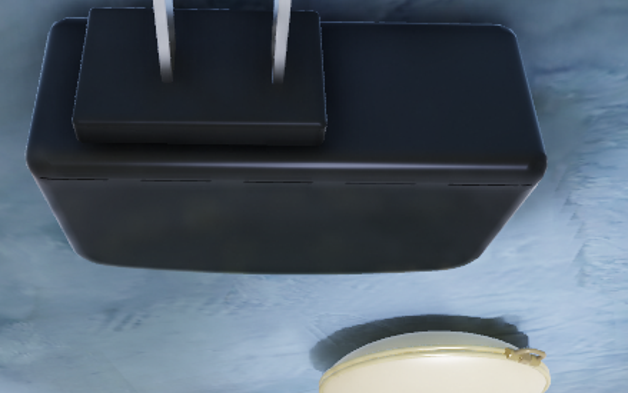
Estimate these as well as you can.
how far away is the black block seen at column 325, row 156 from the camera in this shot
approximately 9.1 cm
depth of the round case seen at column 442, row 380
approximately 19.1 cm
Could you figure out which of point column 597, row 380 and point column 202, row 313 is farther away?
point column 597, row 380
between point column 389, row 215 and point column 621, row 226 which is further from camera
point column 621, row 226
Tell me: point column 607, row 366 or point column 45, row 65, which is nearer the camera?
point column 45, row 65
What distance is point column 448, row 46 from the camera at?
approximately 10.1 cm
